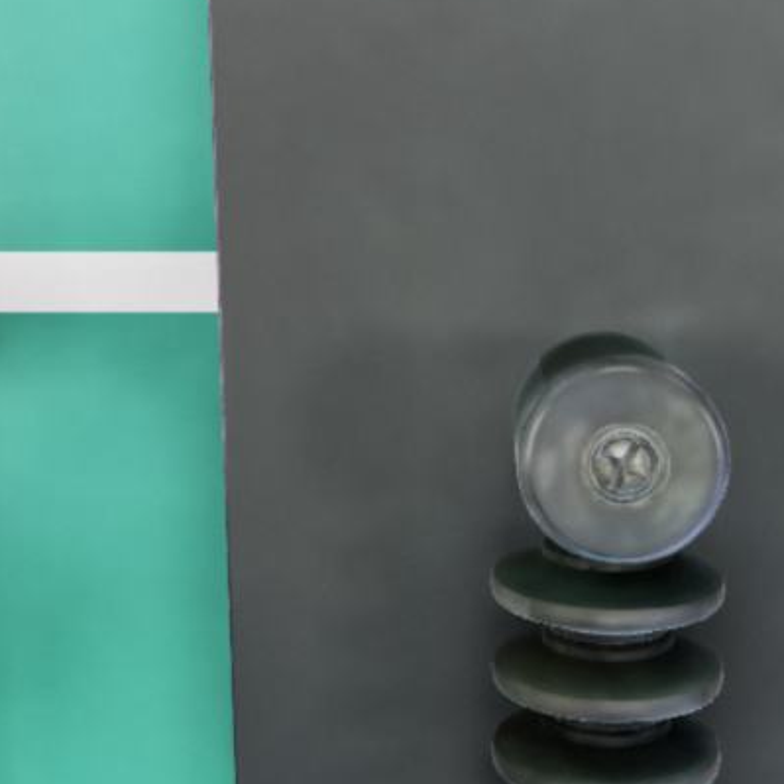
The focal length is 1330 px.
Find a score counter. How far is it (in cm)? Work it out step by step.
Location: (647, 454)
Edge pixels: (538, 525), (686, 377)
Apparent size = √((686 − 538)² + (525 − 377)²) = 209 px
Actual size ≈ 2.6 cm
Depth = focal length × actual size ÷ apparent size = 1330 × 2.6 ÷ 209 = 16.5 cm
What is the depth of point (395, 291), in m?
0.19
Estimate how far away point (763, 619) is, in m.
0.20
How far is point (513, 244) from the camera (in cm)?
19.3
